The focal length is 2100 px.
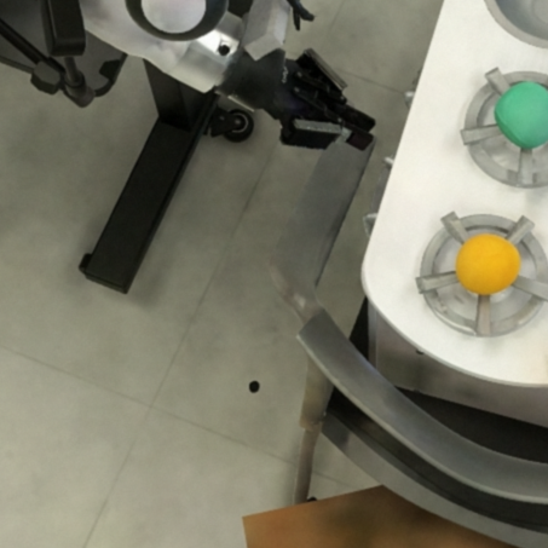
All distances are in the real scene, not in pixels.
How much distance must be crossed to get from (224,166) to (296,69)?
95.4cm

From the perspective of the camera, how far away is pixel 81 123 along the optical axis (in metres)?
3.207

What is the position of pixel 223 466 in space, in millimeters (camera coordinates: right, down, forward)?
(-72, 273, 2995)

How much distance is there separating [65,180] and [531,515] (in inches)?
40.34

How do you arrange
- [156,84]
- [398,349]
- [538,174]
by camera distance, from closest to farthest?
[538,174] < [398,349] < [156,84]

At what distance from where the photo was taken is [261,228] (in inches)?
123.17

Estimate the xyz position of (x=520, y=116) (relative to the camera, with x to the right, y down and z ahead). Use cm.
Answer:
(25.2, -16.1, 213.3)

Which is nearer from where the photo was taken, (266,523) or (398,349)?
(398,349)

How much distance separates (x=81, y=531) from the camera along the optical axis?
9.746 ft

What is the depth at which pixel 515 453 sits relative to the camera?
99.60 inches

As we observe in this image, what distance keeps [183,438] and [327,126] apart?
93.8cm

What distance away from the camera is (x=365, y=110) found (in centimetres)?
319.2

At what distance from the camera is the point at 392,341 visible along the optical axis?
2.363 meters

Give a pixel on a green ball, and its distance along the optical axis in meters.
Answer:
(523, 121), 2.133 meters

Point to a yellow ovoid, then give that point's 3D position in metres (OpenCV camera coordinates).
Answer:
[482, 267], at (0.206, -0.006, 2.073)

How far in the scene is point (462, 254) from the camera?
82.22 inches

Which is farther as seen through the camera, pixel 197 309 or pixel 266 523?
pixel 197 309

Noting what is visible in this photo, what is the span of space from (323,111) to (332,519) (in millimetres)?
640

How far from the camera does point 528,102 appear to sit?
2.131m
